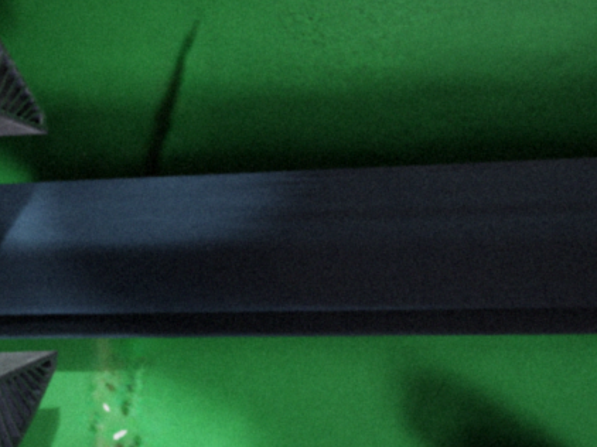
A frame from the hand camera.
Q: In the gripper's own frame, what's the up/down move from the current aim to the spot at (x=161, y=70)?
A) down: 0.068 m
B) up: 0.068 m
A: B
Q: how far forward must the claw go to be level with the spot at (x=367, y=99)
A) 0.070 m
B) 0.151 m
C) 0.329 m
D) 0.032 m
A: D
Q: Give me the side offset to the spot at (x=161, y=70), measured from the fingertips.
A) left: 0.035 m
B) right: 0.035 m
A: B
Q: What would it take, sideways and vertically, for the arm to point at the spot at (x=367, y=99)?
A) right: 0.108 m / up: 0.055 m
B) right: 0.108 m / down: 0.055 m
C) left: 0.108 m / up: 0.055 m
D) left: 0.108 m / down: 0.055 m
A: A
Q: How far should the end effector advance along its axis to be level with the spot at (x=161, y=70)?
A) 0.021 m
B) 0.050 m
C) 0.032 m
A: C
